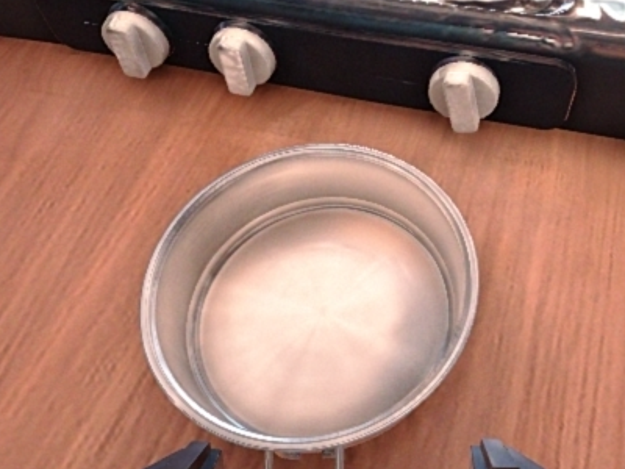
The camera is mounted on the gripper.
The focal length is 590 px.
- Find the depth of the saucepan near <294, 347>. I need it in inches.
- approximately 7.6 inches
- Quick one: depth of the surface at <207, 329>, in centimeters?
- approximately 20.1 centimeters
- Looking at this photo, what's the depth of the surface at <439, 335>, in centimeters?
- approximately 18.6 centimeters
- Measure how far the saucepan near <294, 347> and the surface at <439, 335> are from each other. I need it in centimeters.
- approximately 4.7 centimeters
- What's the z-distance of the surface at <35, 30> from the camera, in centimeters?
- approximately 28.8 centimeters
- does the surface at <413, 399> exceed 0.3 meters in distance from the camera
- no
